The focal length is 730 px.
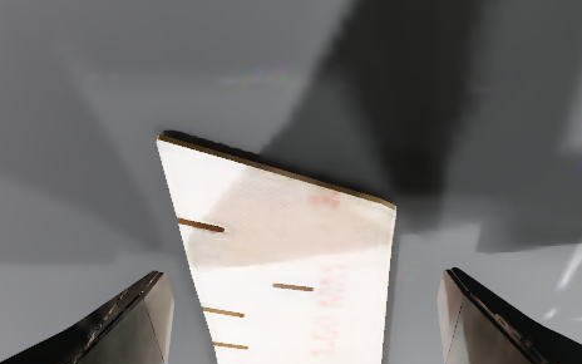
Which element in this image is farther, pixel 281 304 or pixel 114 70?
pixel 281 304

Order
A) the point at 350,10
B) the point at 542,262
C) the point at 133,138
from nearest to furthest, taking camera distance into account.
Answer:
the point at 350,10 → the point at 133,138 → the point at 542,262

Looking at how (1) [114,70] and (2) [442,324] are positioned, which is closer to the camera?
(1) [114,70]

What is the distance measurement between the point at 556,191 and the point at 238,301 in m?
0.072

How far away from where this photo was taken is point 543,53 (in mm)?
118

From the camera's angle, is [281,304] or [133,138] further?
[281,304]

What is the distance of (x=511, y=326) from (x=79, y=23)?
79 millimetres

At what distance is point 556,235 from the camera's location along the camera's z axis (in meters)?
0.154

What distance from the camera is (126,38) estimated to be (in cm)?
11.5

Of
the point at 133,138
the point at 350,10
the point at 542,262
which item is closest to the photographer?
the point at 350,10

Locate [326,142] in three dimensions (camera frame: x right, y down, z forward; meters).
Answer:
(0.006, -0.007, 0.133)

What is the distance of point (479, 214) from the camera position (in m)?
0.148

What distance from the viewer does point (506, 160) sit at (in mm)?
137

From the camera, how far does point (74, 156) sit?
0.135 metres

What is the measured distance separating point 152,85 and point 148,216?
3.5 centimetres

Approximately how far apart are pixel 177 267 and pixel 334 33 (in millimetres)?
70

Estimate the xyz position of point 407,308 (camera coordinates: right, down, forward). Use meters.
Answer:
(0.027, 0.029, 0.174)

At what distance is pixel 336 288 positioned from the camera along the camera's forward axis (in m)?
0.163

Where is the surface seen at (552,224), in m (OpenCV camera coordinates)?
(0.054, 0.009, 0.151)

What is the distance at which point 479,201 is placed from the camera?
145mm

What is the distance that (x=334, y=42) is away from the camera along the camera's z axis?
116mm

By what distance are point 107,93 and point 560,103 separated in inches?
3.06

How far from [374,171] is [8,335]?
4.04 inches
